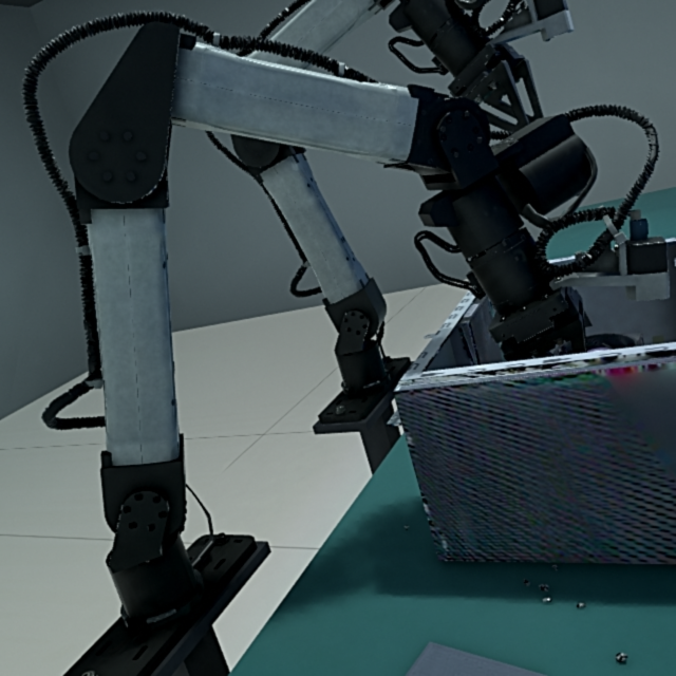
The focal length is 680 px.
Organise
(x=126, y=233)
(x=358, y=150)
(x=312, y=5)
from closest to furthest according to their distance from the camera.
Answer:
(x=126, y=233) → (x=358, y=150) → (x=312, y=5)

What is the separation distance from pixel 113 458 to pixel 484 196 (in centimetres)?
35.7

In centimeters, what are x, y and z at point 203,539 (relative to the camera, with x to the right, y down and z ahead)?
(-13.4, 20.0, 67.0)

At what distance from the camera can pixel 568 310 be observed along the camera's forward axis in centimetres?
54.3

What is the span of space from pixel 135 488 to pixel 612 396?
14.09 inches

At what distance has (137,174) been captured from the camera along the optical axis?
46.6 cm

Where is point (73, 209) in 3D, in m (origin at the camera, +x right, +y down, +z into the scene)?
(-0.195, -0.095, 0.498)

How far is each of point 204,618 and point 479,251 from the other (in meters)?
0.381

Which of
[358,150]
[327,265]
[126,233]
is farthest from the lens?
[327,265]

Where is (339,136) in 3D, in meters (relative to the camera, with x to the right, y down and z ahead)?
(0.001, -0.152, 0.511)

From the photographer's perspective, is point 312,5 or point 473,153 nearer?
point 473,153

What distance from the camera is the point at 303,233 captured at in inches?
35.19

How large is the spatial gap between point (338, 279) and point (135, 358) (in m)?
0.426

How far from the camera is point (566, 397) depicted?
480 mm

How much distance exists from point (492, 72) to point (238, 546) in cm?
55.5

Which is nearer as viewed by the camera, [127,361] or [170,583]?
[127,361]

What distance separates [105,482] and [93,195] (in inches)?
8.42

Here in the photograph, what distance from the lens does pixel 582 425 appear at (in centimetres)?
48.2

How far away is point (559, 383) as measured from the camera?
0.478 m

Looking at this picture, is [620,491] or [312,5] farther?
[312,5]

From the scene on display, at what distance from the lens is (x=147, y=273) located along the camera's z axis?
501 mm

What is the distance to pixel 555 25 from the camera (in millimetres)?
730

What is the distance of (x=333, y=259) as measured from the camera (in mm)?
895
